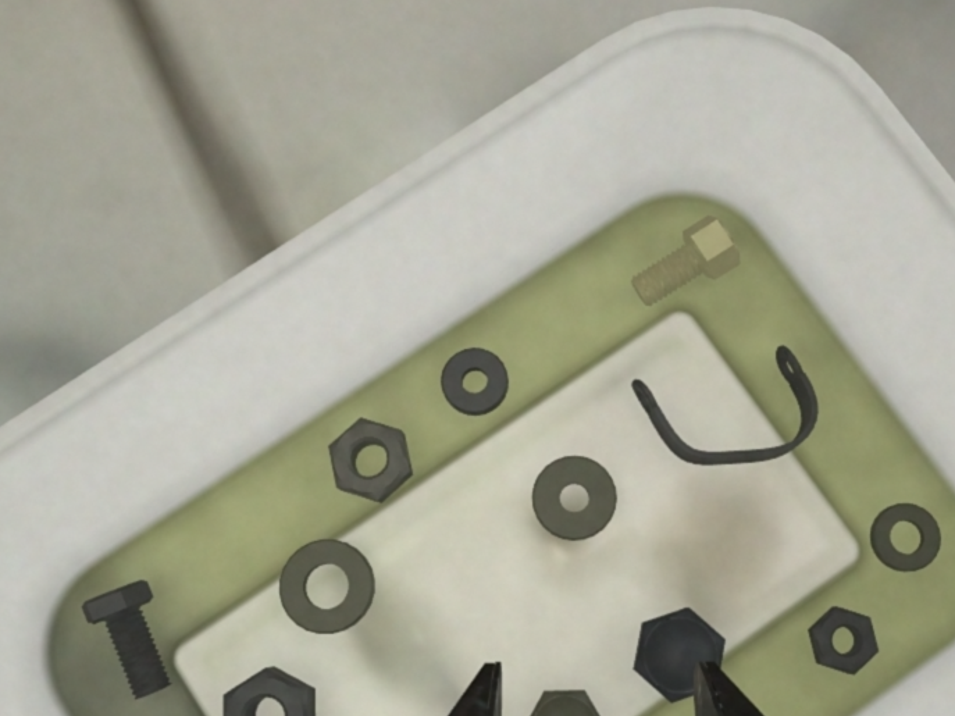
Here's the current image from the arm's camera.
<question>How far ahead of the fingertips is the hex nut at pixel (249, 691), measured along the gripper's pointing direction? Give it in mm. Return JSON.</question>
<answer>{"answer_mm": 46}</answer>
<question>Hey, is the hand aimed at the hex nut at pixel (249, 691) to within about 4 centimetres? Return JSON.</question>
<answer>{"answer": false}</answer>
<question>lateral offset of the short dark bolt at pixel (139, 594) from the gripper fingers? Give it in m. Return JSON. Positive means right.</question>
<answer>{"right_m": -0.081}</answer>
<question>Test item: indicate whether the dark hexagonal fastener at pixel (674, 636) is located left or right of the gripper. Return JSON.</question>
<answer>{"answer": "right"}</answer>
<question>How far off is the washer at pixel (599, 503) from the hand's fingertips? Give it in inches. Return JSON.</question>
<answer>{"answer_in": 2.7}</answer>
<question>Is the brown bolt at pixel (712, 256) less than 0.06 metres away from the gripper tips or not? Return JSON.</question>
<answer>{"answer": false}</answer>
